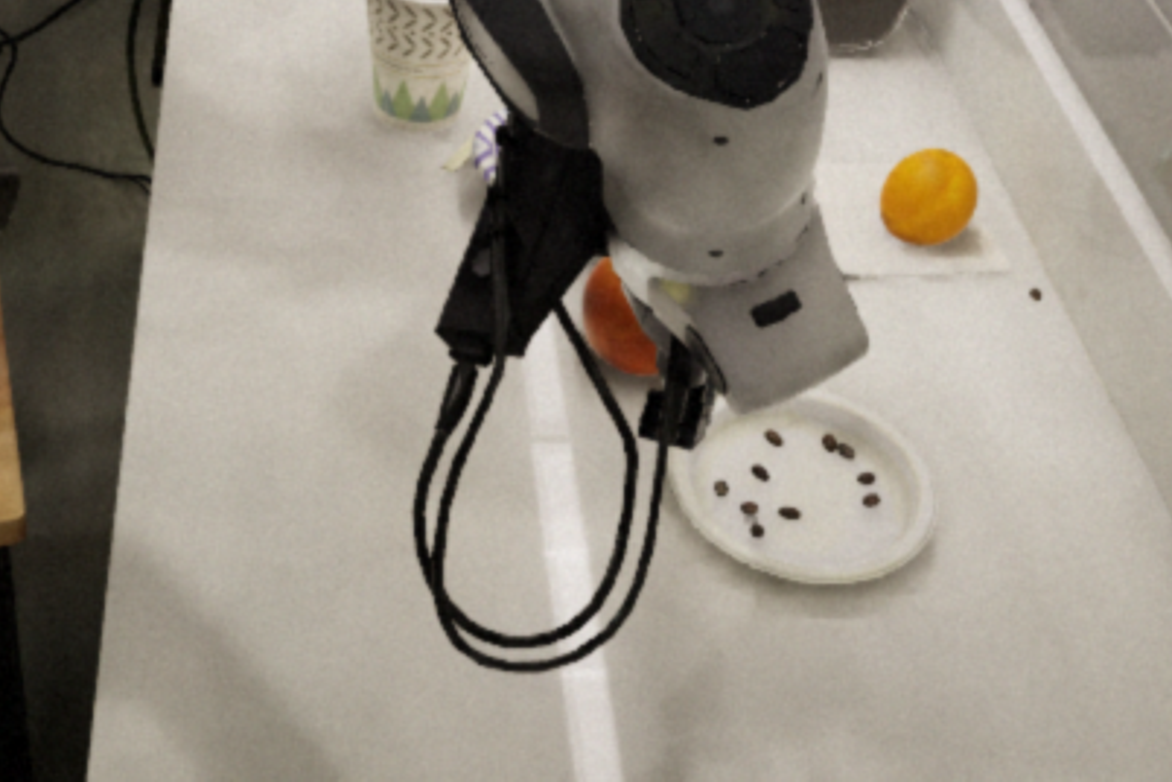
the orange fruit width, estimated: 65 mm
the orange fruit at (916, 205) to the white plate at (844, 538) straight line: 283 mm
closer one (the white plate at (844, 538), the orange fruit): the white plate
